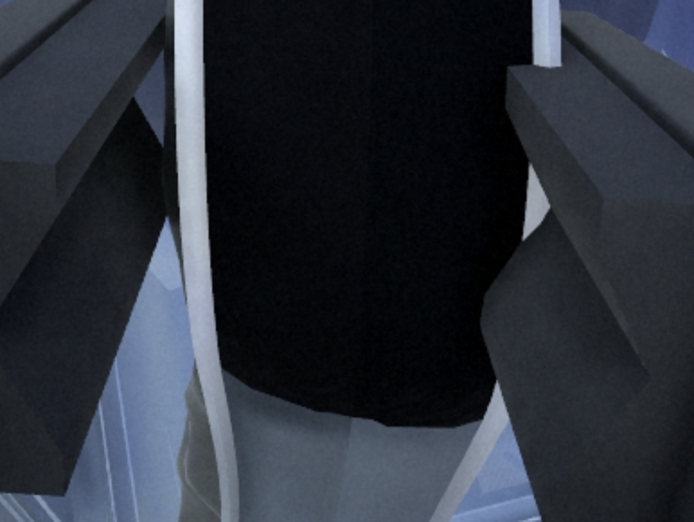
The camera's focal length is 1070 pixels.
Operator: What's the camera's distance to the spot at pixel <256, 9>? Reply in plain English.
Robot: Close to 84 millimeters.
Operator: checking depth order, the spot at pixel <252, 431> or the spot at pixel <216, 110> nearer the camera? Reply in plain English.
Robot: That's the spot at pixel <216, 110>.
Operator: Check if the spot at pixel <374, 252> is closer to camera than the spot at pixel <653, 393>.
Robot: No
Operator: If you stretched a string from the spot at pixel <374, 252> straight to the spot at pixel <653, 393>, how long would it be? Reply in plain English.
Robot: 31 millimeters or so.
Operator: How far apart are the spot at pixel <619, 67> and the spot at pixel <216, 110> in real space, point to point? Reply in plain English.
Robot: Around 32 millimeters, point to point.
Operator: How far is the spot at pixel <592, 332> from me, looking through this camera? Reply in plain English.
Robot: Depth: 71 millimeters.
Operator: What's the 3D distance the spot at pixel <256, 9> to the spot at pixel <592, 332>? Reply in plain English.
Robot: About 36 millimeters apart.
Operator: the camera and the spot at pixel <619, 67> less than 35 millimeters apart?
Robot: No
